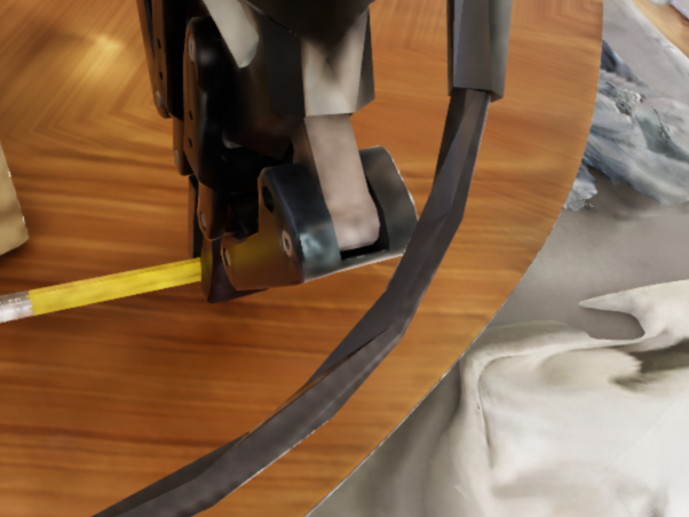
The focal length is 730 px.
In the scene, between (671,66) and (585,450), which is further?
(671,66)

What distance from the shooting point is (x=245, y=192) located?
8.77 inches

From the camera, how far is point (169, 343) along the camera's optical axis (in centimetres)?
24.0

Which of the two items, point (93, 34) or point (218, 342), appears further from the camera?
point (93, 34)

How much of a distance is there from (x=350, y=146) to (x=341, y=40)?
2.0 centimetres

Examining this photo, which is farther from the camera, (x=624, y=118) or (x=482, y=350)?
(x=624, y=118)

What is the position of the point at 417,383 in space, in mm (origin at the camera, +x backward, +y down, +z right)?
(-243, 42, 24)

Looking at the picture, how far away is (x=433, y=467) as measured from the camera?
0.70 metres

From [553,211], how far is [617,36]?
118.1 centimetres

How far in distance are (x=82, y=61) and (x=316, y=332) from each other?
168 mm

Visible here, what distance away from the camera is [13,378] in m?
0.23

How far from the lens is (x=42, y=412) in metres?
0.22

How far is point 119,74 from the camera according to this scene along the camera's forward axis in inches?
12.58

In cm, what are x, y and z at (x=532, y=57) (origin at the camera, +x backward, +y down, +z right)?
(-37.3, -10.4, 9.7)

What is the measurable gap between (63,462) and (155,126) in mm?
145

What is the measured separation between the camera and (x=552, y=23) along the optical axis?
39.6 cm

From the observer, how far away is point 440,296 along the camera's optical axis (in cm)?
26.7
